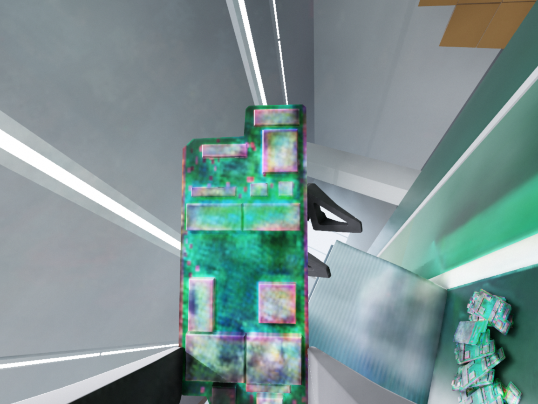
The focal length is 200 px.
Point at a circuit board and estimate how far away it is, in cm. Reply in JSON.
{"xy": [262, 284], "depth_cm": 6.0}
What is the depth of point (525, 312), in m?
0.263
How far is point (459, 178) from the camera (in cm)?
66.0
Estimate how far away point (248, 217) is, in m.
0.061
